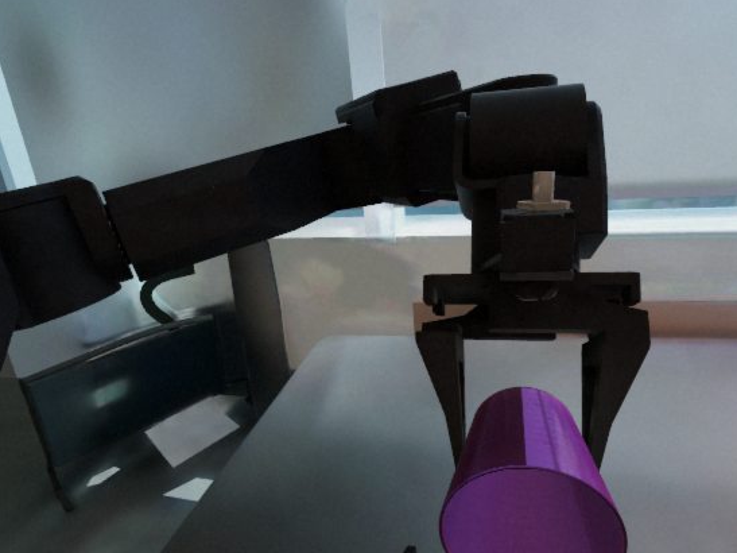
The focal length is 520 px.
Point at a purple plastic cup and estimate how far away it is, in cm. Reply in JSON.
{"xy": [518, 476], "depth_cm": 29.0}
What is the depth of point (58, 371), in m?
1.592
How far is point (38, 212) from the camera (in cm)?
41.0
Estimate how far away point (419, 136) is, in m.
0.421
